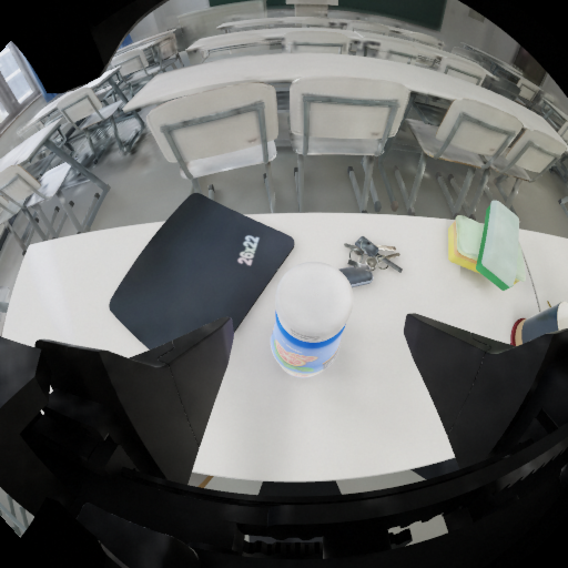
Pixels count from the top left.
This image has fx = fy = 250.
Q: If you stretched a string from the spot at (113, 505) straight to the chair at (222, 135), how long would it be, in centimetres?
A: 94.8
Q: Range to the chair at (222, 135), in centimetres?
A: 76.6
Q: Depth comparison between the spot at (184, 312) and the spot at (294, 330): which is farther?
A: spot at (184, 312)
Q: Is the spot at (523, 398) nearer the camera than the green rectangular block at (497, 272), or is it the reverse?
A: spot at (523, 398)
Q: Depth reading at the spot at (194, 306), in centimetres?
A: 34.6
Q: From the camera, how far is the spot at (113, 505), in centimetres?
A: 2.7
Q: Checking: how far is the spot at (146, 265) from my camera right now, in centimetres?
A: 37.7
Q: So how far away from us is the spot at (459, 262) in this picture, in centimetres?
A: 35.1
